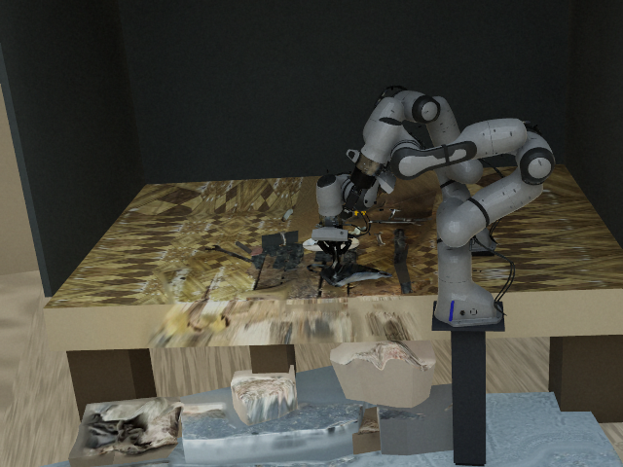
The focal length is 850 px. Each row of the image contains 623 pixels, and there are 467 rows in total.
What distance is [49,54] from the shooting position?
132.19 inches

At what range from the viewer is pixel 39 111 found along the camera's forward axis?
10.636ft

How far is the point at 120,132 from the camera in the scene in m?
4.195

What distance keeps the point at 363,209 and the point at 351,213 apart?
0.092 meters

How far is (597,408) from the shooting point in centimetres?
326.0

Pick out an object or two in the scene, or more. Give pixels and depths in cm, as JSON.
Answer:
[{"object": "dark grey mat", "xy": [297, 253], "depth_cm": 351.0}, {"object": "long dark flat strip", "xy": [405, 286], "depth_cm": 313.0}, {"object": "dark grey seat cover", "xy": [343, 278], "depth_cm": 322.1}]

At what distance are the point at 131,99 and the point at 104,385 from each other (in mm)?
1651

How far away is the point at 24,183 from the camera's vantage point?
3.125 m

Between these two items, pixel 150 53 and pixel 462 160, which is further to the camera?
pixel 150 53

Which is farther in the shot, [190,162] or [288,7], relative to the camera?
[190,162]

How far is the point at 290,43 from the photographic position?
425.4cm

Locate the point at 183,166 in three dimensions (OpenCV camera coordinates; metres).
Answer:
(-0.682, -0.355, 4.535)

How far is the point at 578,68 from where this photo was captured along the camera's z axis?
3.932 m

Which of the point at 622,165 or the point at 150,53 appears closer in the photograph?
the point at 622,165

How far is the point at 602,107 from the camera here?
11.574 feet

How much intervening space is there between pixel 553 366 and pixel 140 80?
8.109ft

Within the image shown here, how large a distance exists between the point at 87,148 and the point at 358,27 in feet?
4.766

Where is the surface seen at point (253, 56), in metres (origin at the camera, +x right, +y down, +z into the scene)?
(-0.292, -0.890, 4.293)
